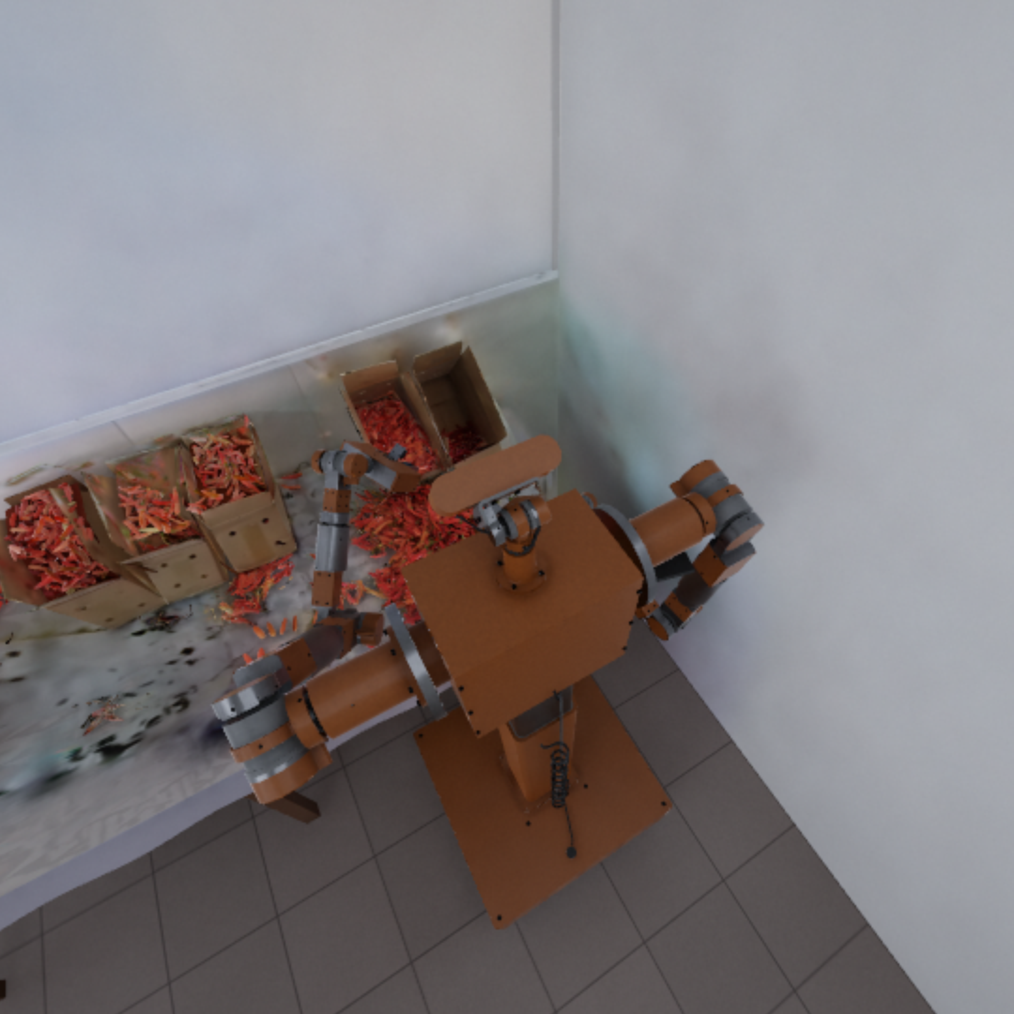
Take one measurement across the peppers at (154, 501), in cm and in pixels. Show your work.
Actual span: about 13.0 cm
Opposite edges: (124, 511), (178, 495)
Apparent span = sqrt((178 - 124)^2 + (511 - 495)^2) = 56 px
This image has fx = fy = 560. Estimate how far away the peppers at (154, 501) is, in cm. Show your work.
Depth = focal length * actual span / apparent span = 560 * 13.0 / 56 = 130.0 cm
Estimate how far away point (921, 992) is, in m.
1.547
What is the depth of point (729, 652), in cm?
169.9
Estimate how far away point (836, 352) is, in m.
0.939
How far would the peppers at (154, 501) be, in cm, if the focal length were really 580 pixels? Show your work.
Depth = focal length * actual span / apparent span = 580 * 13.0 / 56 = 134.6 cm
